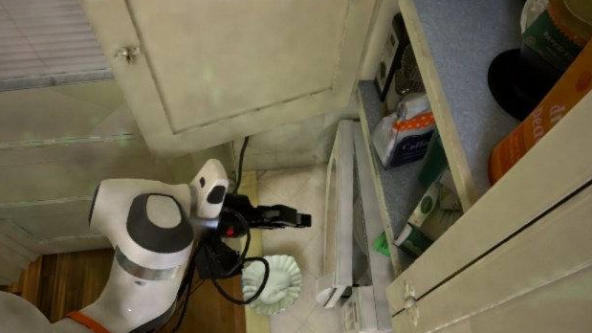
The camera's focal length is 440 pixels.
which farther pixel column 306, row 267 or pixel column 496, row 152 = pixel column 306, row 267
pixel column 93, row 77 or pixel column 575, row 76 in front = pixel column 575, row 76
distance camera to pixel column 515, row 206 = 35 cm
pixel column 128, row 236 distance from viewpoint = 54 cm
lens-to-pixel column 10, row 154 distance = 122 cm
distance between pixel column 10, row 154 and pixel column 306, row 267 = 88 cm
